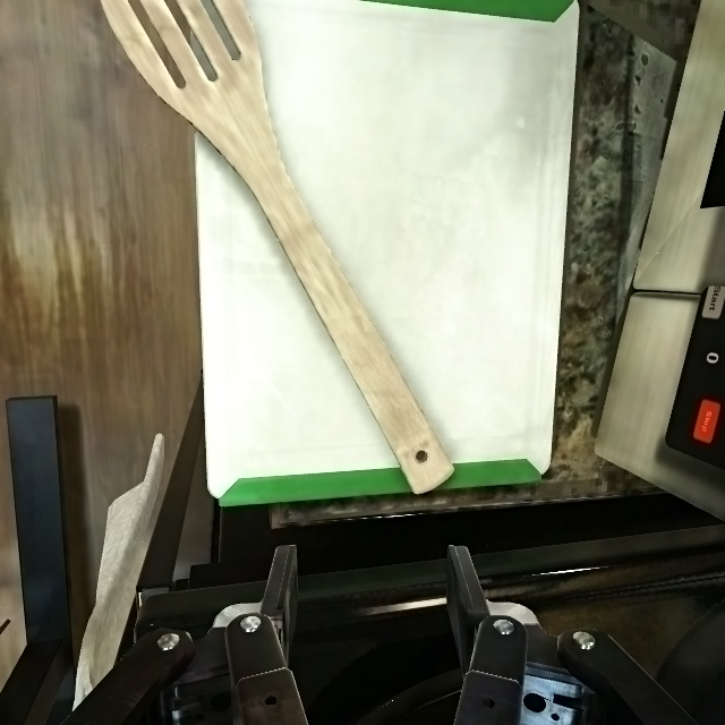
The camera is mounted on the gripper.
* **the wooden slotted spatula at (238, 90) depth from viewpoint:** 27.7 cm
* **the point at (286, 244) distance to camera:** 29.4 cm
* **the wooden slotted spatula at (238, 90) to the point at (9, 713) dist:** 104.2 cm
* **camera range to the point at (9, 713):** 90.5 cm
